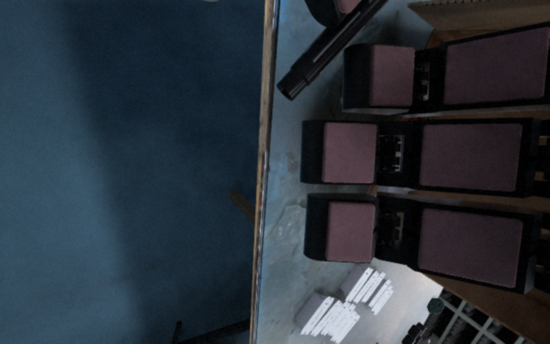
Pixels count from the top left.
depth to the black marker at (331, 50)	99 mm
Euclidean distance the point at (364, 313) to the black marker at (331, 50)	811 mm
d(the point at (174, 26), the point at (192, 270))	1067 mm
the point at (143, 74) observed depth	814 mm
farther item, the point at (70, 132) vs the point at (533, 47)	The point at (70, 132)
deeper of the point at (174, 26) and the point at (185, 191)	The point at (185, 191)
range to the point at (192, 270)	1276 mm
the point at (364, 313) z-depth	730 mm
